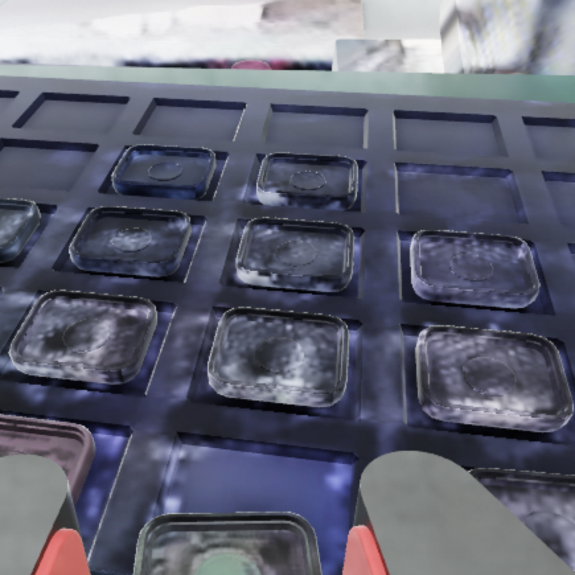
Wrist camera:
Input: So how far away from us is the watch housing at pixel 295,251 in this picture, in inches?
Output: The camera is 9.7 in from the watch housing at pixel 295,251.
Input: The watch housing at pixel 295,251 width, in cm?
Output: Around 4.7 cm, I'd say.
